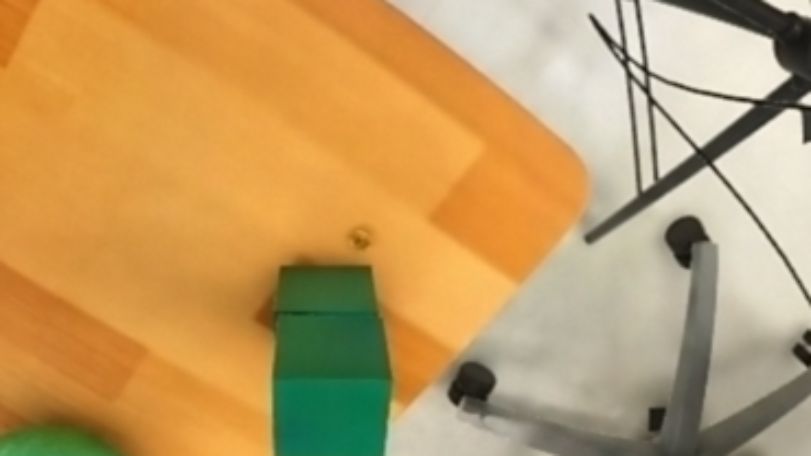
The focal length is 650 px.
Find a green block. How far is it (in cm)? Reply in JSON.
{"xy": [353, 358], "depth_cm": 15.9}
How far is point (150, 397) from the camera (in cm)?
22.7
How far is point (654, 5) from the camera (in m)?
0.684
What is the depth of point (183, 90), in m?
0.177
